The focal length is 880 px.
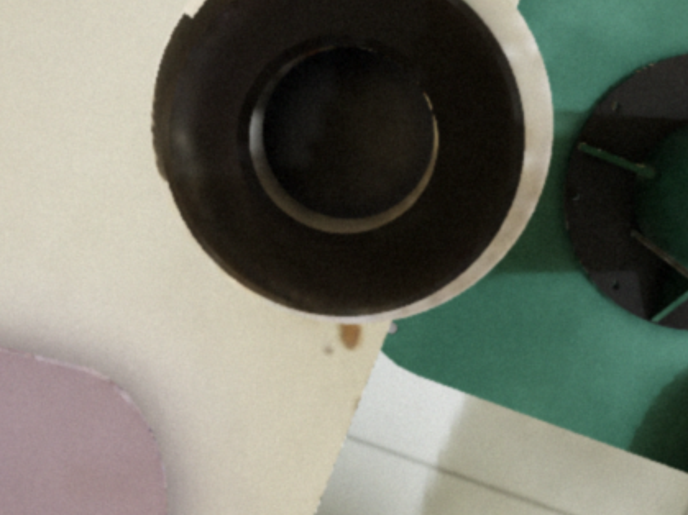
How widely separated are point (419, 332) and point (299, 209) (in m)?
0.726

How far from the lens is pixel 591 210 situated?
762 millimetres

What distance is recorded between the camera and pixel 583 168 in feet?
2.476

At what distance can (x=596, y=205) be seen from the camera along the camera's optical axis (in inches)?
29.96

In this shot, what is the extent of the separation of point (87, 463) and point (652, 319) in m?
0.646

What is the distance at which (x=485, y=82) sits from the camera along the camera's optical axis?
78 millimetres

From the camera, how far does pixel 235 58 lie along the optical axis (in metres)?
0.079

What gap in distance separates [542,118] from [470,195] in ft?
0.055

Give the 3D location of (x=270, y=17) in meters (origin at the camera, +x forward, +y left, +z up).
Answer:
(0.078, 0.007, 0.022)

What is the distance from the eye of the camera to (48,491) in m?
0.224

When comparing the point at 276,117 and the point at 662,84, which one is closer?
the point at 276,117

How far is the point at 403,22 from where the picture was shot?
0.255 ft

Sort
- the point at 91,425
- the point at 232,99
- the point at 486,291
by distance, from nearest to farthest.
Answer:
the point at 232,99 → the point at 91,425 → the point at 486,291

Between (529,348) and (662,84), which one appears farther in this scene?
(529,348)

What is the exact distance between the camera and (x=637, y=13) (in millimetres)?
732

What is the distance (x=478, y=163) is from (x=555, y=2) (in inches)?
27.91

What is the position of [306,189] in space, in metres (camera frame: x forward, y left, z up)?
(0.090, 0.004, 0.007)
